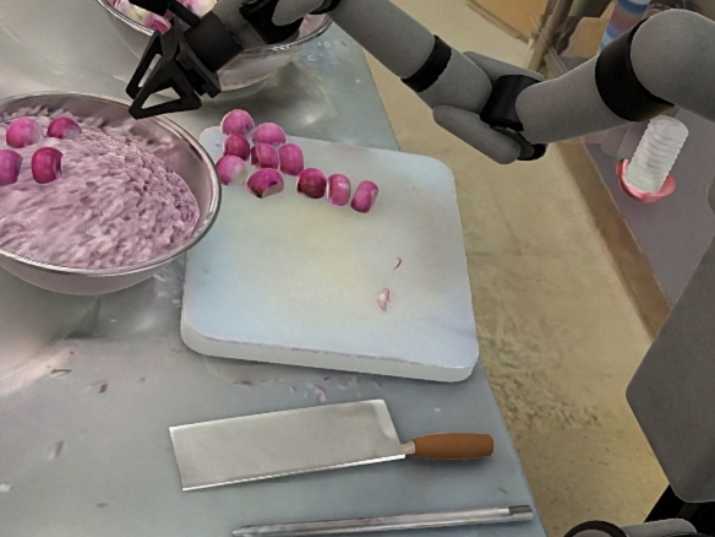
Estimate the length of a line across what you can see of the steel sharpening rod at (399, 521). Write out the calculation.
Physical size: about 32.6 cm
Endpoints: (231, 533), (532, 512)
Apparent size = sqrt((532 - 231)^2 + (533 - 512)^2) = 302 px
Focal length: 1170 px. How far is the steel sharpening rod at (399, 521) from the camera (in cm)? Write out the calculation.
Distance = focal length * physical size / apparent size = 1170 * 32.6 / 302 = 126.3 cm
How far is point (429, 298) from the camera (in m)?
1.42
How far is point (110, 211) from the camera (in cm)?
128.2
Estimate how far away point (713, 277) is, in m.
1.17
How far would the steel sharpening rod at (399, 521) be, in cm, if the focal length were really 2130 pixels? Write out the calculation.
Distance = focal length * physical size / apparent size = 2130 * 32.6 / 302 = 229.9 cm
